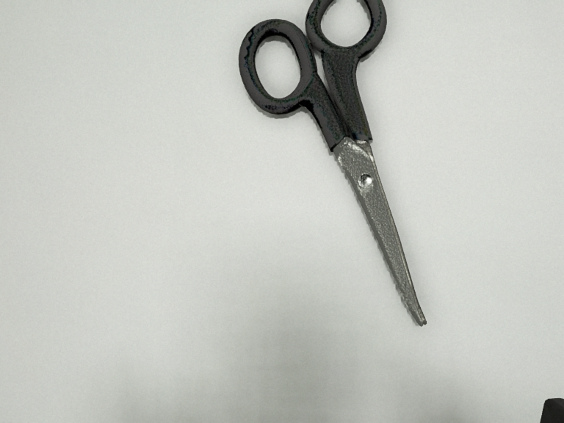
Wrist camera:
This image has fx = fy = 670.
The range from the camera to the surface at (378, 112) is twenty-three centimetres.
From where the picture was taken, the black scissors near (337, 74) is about twenty-three centimetres away.
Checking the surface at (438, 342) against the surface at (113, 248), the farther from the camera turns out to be the surface at (113, 248).
